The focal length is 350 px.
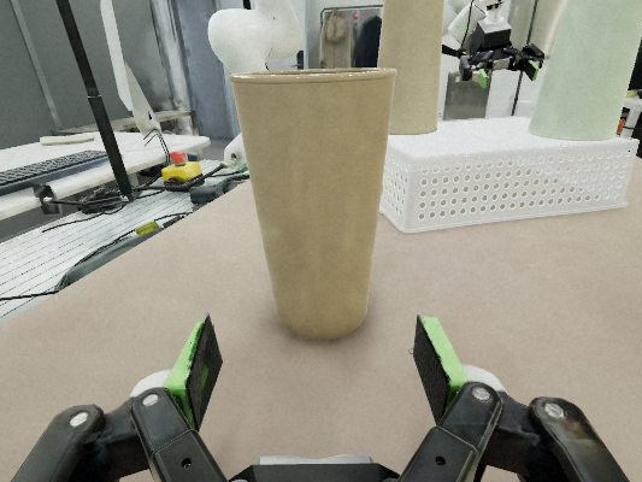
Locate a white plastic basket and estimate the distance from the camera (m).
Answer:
(461, 151), 0.367 m

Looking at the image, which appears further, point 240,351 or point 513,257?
point 513,257

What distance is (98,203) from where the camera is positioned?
0.718 metres

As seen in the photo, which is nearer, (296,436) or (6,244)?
(296,436)

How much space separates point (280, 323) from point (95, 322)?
0.135 m

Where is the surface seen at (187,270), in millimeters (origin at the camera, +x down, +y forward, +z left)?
(27, 316, 121)

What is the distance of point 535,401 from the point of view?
0.335ft

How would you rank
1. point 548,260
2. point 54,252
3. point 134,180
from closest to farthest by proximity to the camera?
point 548,260
point 54,252
point 134,180

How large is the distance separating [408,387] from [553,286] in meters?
0.165

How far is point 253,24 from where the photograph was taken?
800 millimetres

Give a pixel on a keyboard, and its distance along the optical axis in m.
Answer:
[21,177], 0.804 m

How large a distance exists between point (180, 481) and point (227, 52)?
2.910 ft

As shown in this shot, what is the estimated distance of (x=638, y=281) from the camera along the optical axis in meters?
0.285

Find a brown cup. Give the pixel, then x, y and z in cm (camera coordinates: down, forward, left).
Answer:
[312, 248], at (0.4, 19.4, 0.5)

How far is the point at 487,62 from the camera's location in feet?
2.312

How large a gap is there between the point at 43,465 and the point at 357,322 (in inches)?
6.93

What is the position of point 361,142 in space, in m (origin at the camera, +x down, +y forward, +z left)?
(-0.048, 0.171, -0.020)

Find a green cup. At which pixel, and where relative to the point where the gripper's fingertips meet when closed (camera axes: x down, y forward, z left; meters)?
(583, 76), offset (-0.205, 0.200, -0.270)

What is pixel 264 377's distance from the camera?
20.7cm

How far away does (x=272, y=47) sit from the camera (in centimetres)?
85.9

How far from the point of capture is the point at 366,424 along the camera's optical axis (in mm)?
179
